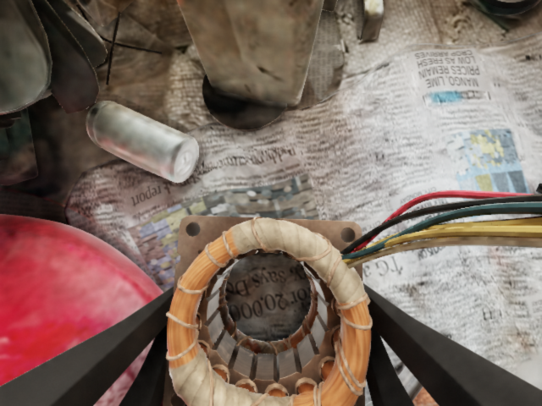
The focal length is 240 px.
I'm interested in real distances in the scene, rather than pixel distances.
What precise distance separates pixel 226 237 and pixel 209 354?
1.82 inches

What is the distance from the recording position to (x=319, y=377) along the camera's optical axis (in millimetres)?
90

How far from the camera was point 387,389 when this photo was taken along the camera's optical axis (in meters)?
0.08

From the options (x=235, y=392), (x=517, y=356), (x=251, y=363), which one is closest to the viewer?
(x=235, y=392)

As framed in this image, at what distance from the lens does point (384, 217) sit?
0.468 ft

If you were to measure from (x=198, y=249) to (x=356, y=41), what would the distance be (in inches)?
6.21

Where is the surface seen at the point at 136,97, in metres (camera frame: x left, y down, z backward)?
(0.084, -0.066, -0.152)

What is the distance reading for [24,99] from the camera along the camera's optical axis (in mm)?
85

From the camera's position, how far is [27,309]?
0.318ft

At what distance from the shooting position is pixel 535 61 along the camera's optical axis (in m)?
0.15

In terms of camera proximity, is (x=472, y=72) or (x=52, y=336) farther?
(x=472, y=72)

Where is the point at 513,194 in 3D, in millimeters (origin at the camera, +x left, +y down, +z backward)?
(-47, -2, -47)

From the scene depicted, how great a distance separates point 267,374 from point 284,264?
5.6cm

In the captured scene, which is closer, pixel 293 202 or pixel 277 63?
pixel 277 63

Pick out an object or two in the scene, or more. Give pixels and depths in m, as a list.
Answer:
- silver capacitor (175, 166): 0.121 m
- wound stator (288, 370): 0.094 m

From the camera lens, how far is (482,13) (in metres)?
0.15

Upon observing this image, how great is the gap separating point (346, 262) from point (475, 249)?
0.11 m

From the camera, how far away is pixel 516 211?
3.9 centimetres
